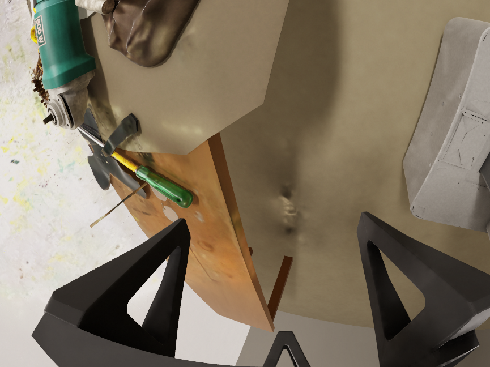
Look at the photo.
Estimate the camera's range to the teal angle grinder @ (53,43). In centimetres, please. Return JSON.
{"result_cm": 15.5}
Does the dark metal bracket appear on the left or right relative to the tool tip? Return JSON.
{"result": "left"}
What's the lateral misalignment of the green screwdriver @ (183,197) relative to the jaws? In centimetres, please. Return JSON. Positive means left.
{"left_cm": 14.0}
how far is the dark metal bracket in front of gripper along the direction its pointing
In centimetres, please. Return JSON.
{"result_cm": 21.1}
